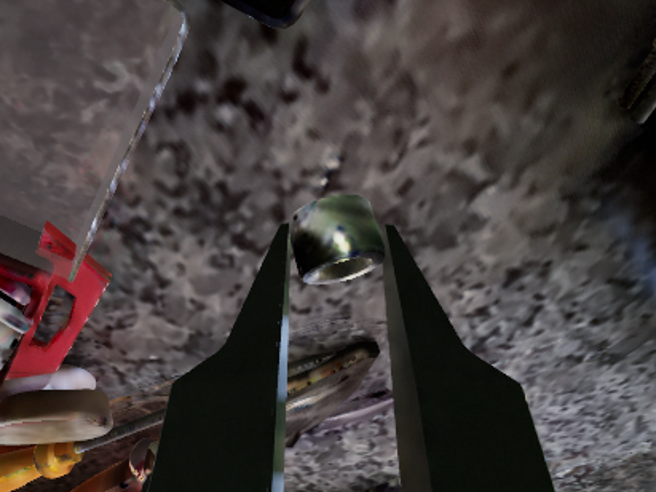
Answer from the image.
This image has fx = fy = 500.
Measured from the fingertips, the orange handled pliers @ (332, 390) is 15 cm away.
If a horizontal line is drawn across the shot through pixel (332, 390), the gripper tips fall above it.
